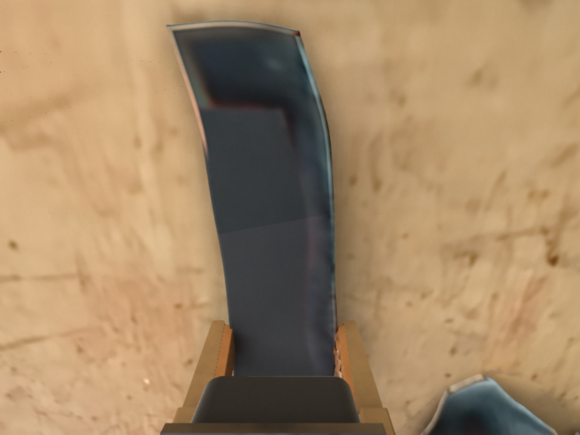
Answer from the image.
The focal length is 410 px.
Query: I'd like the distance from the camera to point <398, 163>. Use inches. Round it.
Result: 5
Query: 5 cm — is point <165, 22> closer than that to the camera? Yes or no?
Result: no
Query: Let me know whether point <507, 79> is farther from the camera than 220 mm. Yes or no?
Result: no
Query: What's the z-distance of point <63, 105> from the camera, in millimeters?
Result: 116
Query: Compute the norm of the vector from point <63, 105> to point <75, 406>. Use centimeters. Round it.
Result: 14
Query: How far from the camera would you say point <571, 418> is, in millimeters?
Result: 184
